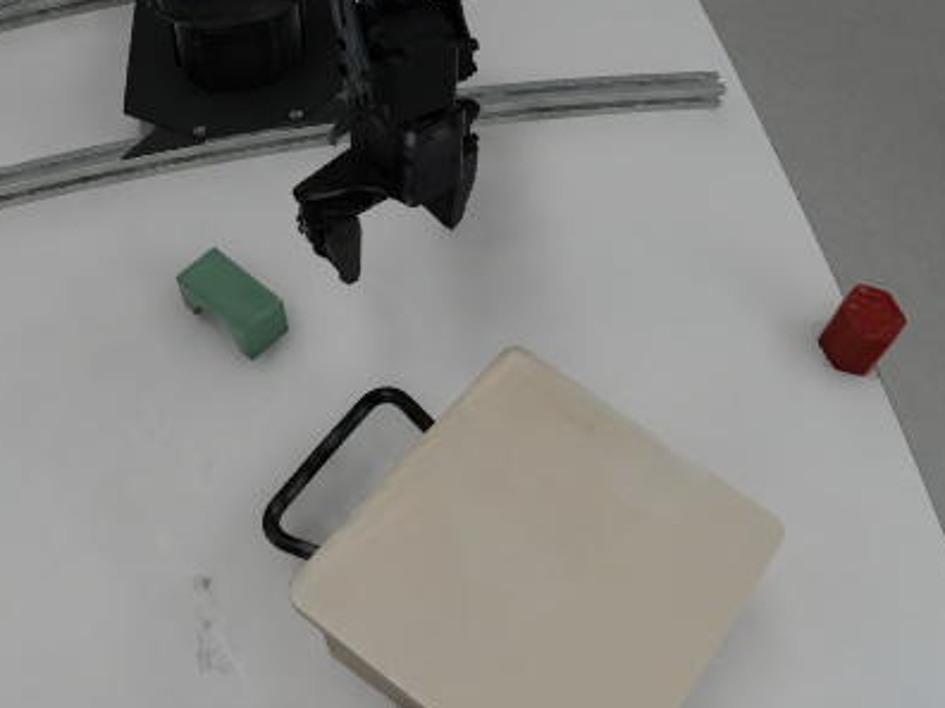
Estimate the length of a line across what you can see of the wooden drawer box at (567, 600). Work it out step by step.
Real size ~ 14.7 cm
Edges: (386, 476), (692, 686)
Size in the image = sqrt((692 - 386)**2 + (686 - 476)**2) = 371 px
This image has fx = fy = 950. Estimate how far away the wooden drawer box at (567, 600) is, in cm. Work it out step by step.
Distance from the camera = focal length * real size / size in the image = 950 * 14.7 / 371 = 37.6 cm
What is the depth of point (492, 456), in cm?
39.0
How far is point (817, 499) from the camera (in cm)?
51.8
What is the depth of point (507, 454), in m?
0.391
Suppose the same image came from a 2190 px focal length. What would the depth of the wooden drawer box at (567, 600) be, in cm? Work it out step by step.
Distance from the camera = focal length * real size / size in the image = 2190 * 14.7 / 371 = 86.8 cm
